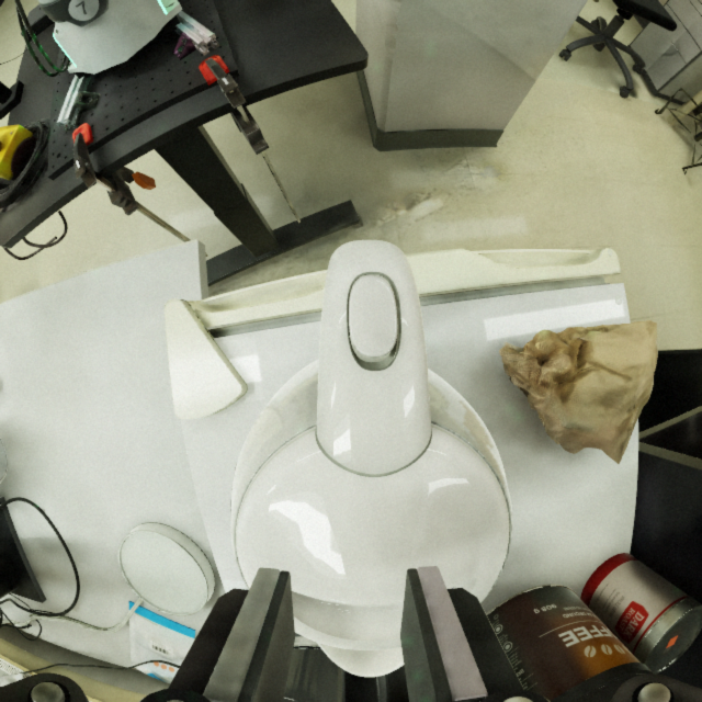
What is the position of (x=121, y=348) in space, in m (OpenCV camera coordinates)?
(-0.331, -0.004, 0.454)

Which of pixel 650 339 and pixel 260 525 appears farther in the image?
pixel 650 339

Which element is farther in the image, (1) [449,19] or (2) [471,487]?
(1) [449,19]

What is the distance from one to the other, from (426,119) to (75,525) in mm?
1396

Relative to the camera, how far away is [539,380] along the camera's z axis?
10.61 inches

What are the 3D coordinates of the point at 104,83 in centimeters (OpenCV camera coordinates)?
(-36.2, -39.3, 34.7)

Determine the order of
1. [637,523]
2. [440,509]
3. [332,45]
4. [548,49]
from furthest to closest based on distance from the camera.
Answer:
1. [548,49]
2. [332,45]
3. [637,523]
4. [440,509]

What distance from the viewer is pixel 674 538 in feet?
0.834

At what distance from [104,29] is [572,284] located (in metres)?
0.626

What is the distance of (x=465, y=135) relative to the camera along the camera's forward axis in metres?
1.102

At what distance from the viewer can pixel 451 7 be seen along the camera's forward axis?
1.789ft

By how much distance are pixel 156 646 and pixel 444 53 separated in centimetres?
146.4

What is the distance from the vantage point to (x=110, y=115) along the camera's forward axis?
0.345 m

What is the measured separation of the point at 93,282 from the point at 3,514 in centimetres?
52.3

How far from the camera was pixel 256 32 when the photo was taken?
0.358 metres

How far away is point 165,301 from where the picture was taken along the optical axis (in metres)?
0.455

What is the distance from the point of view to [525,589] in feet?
1.026

